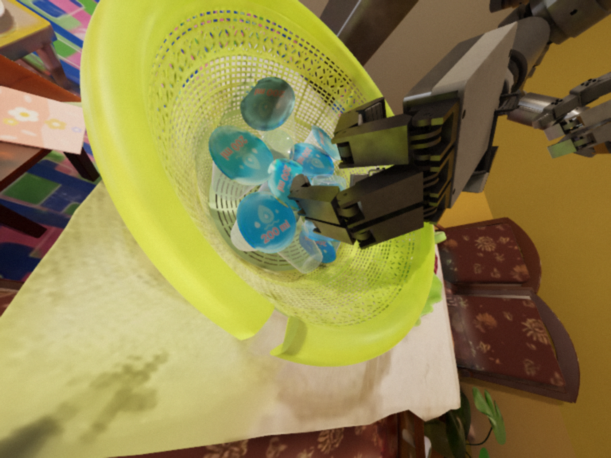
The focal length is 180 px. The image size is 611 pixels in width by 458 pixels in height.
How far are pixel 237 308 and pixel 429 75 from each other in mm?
191

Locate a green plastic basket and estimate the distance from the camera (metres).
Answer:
(134, 130), 0.075 metres

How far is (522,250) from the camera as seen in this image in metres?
1.284

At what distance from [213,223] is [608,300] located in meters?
2.091

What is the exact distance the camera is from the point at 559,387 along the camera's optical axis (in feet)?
3.226

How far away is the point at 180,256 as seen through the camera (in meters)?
0.074

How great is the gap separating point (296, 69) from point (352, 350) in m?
0.321

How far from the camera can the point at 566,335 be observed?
1.028m

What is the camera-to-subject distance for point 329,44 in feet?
0.755

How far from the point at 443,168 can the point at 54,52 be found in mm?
1363

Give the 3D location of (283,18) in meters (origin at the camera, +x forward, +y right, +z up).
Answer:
(0.193, -0.023, 0.224)

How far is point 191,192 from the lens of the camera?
158 millimetres

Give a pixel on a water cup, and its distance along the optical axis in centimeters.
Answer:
(254, 229), 18.7 centimeters

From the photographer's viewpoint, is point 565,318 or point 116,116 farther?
point 565,318

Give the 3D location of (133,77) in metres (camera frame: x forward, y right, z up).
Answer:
(0.080, -0.076, 0.067)

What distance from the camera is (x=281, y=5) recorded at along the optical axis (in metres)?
0.180

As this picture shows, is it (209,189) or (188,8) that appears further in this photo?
(209,189)

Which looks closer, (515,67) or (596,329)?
(515,67)

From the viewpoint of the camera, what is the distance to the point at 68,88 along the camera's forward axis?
2.661 feet
